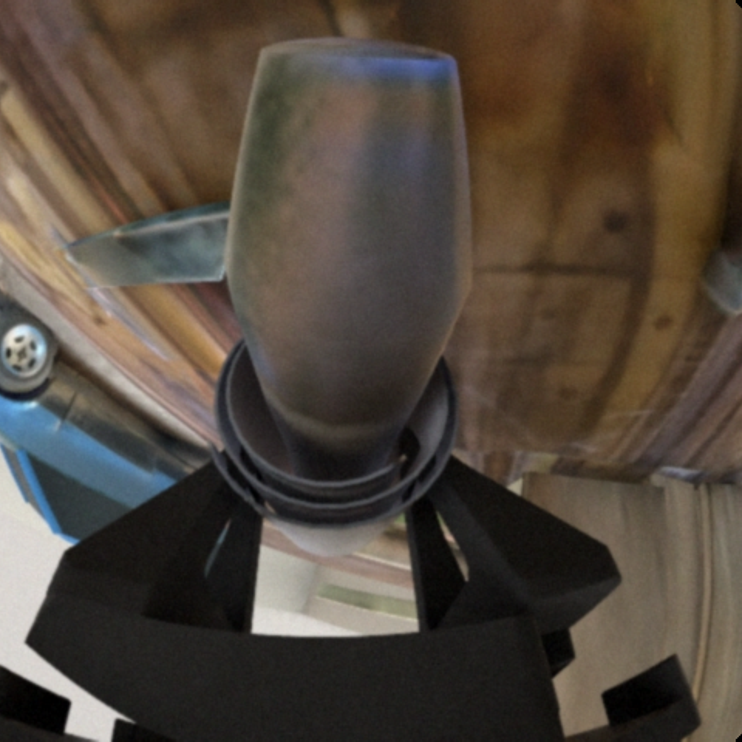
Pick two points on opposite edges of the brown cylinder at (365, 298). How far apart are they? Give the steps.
Physical span ~ 3.2 cm
Opposite edges: (228, 285), (461, 308)
Span in the image = sqrt((461 - 228)**2 + (308 - 285)**2) = 234 px
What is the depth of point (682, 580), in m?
0.184
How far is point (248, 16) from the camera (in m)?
0.079
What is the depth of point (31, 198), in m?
0.164
